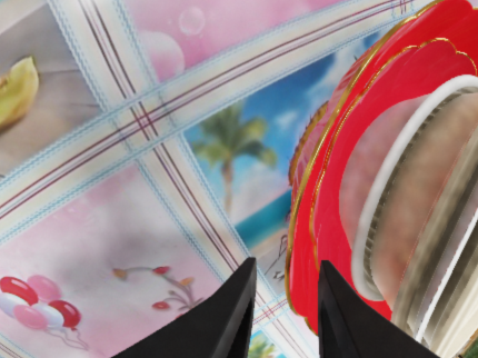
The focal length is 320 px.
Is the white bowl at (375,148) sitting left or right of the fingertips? right
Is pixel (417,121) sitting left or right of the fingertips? right
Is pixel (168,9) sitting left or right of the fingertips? left
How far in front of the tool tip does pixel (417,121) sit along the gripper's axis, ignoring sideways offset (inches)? 1.1
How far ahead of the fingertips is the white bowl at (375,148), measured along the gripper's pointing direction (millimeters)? 44
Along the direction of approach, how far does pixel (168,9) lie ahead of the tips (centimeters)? 2.0
